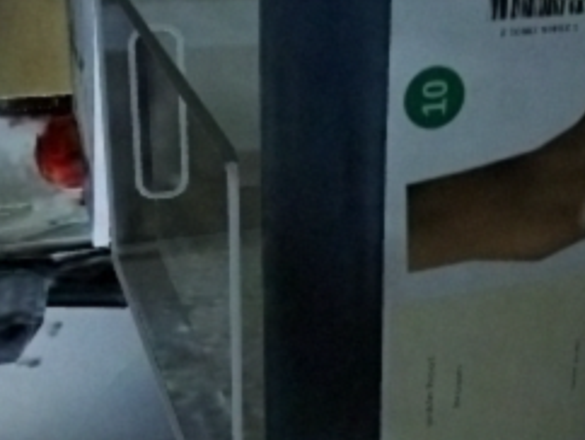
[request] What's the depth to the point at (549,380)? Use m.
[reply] 0.349m
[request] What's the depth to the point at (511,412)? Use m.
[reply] 0.349m
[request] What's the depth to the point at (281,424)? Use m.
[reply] 0.326m
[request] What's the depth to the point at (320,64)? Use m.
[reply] 0.289m
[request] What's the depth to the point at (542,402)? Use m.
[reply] 0.351m
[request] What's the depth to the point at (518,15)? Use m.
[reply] 0.298m
